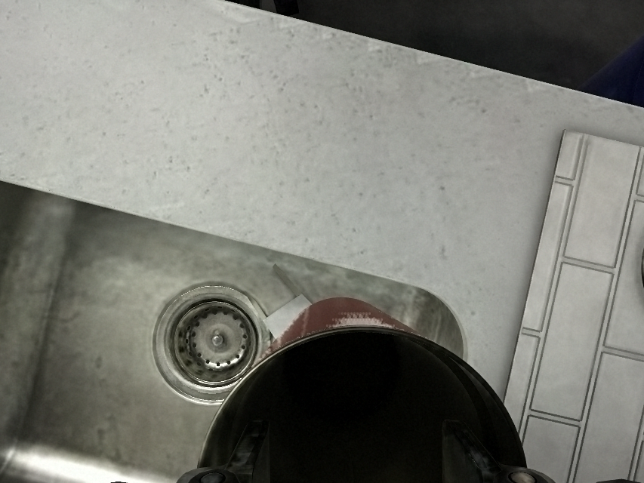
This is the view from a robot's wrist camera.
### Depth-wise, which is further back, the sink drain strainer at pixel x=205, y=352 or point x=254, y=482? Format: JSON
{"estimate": "sink drain strainer at pixel x=205, y=352"}

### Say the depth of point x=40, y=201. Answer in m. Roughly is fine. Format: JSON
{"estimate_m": 0.44}

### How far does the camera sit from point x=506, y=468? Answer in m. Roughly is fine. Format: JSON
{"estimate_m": 0.12}

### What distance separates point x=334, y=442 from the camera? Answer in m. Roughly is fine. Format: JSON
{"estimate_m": 0.23}

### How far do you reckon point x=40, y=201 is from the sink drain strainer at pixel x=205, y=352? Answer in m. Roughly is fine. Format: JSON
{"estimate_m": 0.21}

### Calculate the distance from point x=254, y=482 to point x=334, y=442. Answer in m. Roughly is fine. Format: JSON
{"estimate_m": 0.12}

